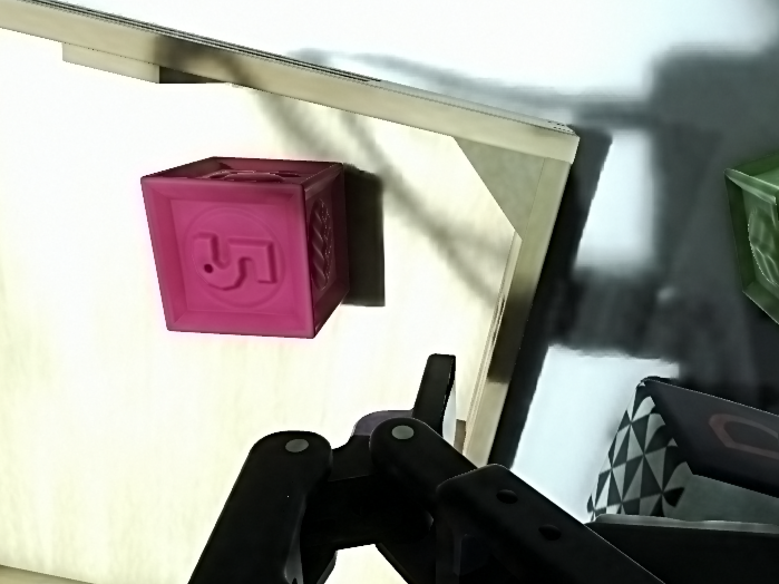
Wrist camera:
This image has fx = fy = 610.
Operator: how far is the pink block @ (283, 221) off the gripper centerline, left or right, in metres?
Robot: 0.104m to the left, approximately.
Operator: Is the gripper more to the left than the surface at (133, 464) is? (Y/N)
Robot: N.
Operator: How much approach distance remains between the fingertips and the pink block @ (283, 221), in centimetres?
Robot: Approx. 4.6cm.
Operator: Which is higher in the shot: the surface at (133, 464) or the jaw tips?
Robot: The jaw tips are higher in the shot.
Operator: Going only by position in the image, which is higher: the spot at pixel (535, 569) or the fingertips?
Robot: The fingertips are higher in the image.
